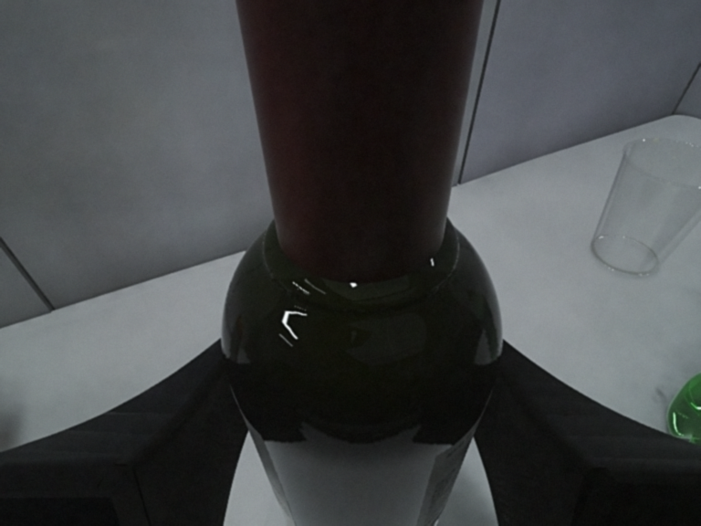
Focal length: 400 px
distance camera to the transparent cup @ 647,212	0.303 m.
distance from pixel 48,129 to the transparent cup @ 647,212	0.415 m.
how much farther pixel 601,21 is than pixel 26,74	0.176 m.
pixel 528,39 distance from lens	0.374 m.
